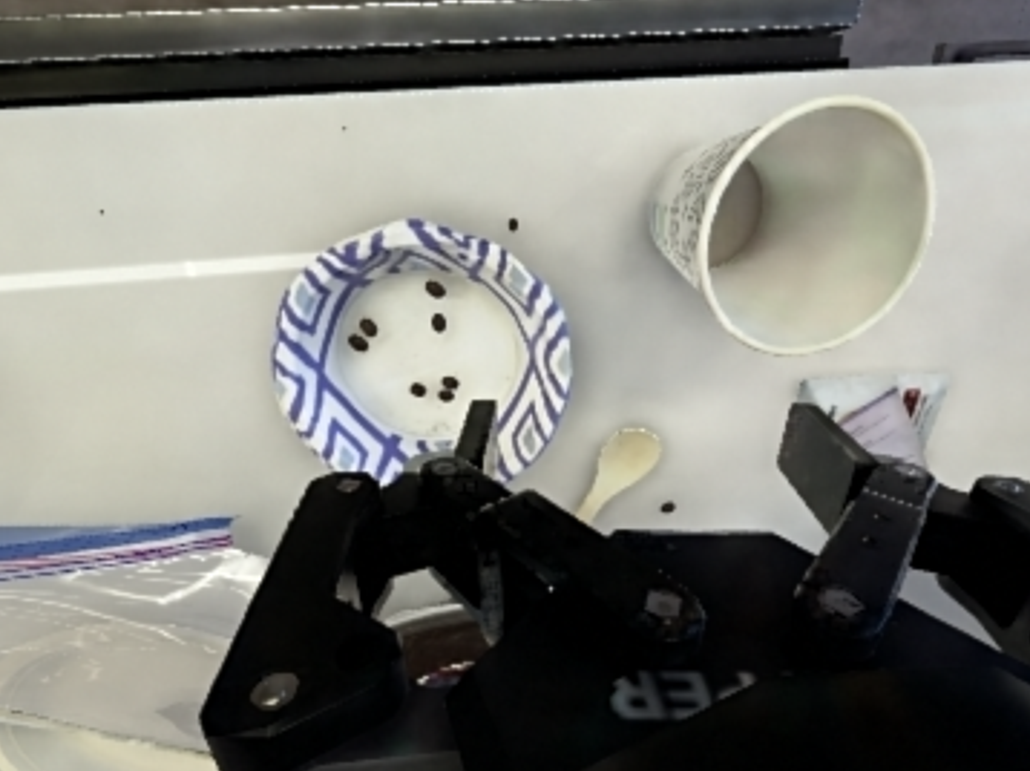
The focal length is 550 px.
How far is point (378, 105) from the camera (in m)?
0.255
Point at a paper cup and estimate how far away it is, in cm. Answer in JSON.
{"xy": [807, 260], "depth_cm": 25.7}
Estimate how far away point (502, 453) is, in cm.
31.7
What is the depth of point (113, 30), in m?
0.270
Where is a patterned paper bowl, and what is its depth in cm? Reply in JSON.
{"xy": [346, 421], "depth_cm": 30.6}
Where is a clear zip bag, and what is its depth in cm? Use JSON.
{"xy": [99, 605], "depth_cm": 29.8}
